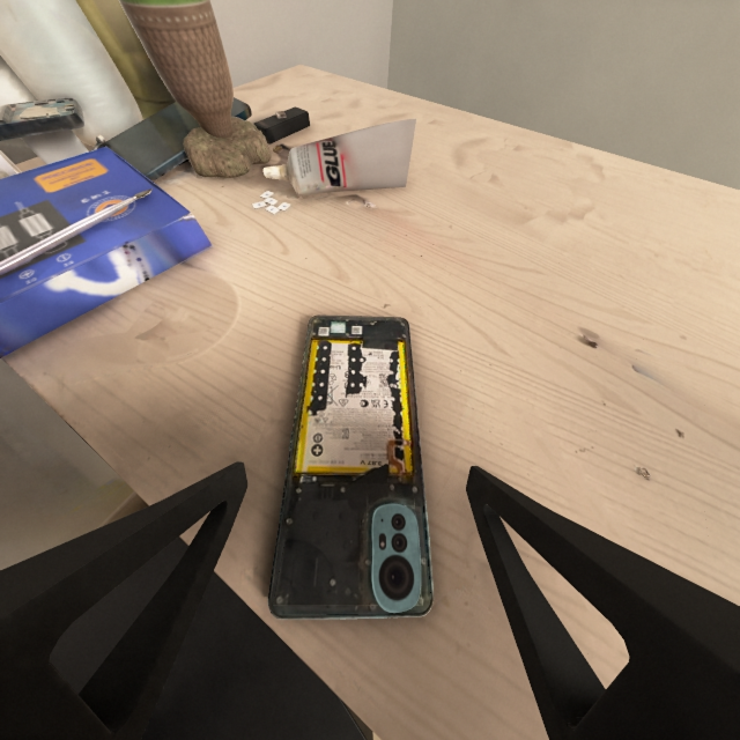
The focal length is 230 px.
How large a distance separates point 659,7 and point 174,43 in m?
0.765

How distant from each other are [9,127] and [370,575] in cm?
41.9

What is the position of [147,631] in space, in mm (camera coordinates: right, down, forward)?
(-62, 73, 65)

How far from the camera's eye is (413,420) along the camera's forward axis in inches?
5.46

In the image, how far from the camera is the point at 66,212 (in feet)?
0.589

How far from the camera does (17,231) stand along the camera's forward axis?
0.552ft

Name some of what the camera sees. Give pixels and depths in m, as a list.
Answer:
- black rectangular box (297, 119): 0.305 m
- grey glue tube (315, 169): 0.220 m
- opened smartphone (345, 556): 0.108 m
- brown textured container (187, 29): 0.182 m

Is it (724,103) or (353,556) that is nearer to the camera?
(353,556)

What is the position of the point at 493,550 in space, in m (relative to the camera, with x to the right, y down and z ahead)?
(0.044, 0.065, 0.084)

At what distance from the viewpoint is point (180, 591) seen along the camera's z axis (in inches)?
2.79

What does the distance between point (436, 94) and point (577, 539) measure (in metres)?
0.960

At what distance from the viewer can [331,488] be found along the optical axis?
0.121 meters

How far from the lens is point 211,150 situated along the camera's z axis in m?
0.243

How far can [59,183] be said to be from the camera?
0.641 ft

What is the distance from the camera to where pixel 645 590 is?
42 mm

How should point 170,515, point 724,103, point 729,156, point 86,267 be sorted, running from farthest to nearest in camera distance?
point 729,156, point 724,103, point 86,267, point 170,515

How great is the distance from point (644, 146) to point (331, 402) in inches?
34.33

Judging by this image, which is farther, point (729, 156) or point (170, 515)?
point (729, 156)
